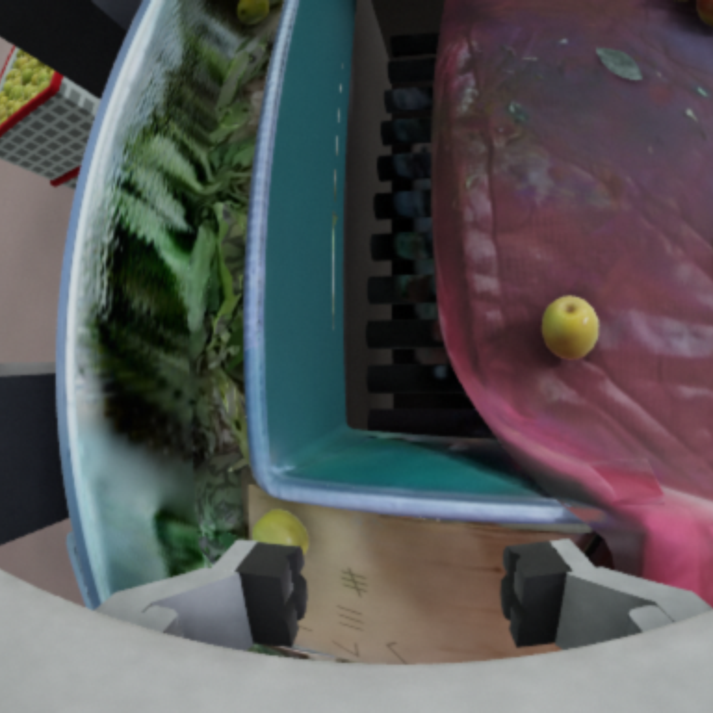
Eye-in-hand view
The gripper must shift which way to line up with the plum at [574, 338], left or right?
right
Is the leaf at [231, 75] less than 900 millimeters from the gripper's fingertips? Yes or no?
yes
how far forward must the claw go to be level with the plum at [574, 338]
89 millimeters
